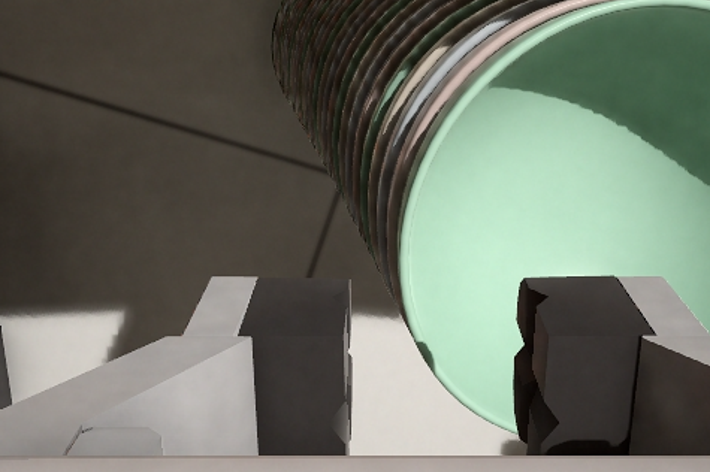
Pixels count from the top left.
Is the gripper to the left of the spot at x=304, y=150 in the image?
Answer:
no
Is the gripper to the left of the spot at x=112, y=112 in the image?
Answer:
no
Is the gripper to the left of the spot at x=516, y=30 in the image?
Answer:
yes
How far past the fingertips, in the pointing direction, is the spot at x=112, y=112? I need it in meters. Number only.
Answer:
0.273
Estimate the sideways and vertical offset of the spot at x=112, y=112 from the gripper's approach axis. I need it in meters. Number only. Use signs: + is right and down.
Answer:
(-0.118, 0.030)
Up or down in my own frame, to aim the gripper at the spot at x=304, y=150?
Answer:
down
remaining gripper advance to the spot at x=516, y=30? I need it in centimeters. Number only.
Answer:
4.3
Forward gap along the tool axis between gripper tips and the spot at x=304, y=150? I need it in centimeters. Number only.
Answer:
28.8
